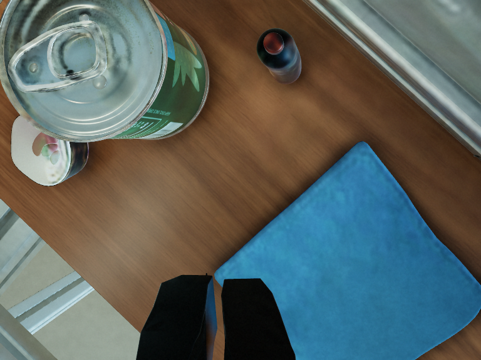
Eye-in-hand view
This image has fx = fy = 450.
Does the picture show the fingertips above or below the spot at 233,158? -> In the picture, the fingertips are below the spot at 233,158.
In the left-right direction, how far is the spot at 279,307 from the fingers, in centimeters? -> About 2.8 centimeters right, I think.
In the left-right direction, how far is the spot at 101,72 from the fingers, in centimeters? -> About 4.6 centimeters left, I think.
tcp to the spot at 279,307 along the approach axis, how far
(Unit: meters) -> That'd be 0.073 meters.
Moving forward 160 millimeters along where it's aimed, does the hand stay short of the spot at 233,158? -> no
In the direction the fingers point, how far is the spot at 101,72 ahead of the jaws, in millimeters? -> Looks like 64 millimeters.
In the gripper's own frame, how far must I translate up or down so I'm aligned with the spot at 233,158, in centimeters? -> Move 1.2 centimeters down.
